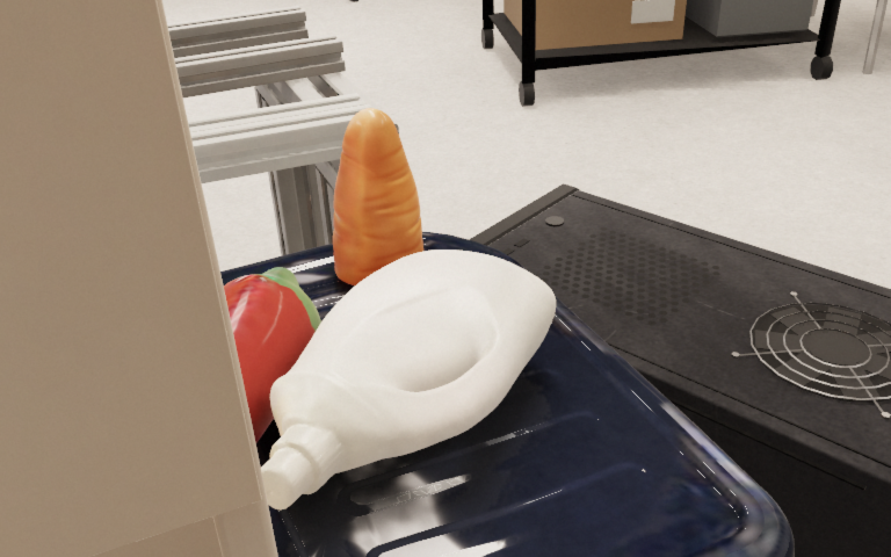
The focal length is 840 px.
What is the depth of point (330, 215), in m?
0.509
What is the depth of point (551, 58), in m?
1.832
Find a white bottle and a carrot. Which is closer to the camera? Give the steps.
White bottle: at (413, 390), depth ~ 19.9 cm
Carrot: at (369, 226), depth ~ 26.3 cm
Comparison: 19.9 < 26.3
Answer: white bottle
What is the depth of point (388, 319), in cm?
20.5
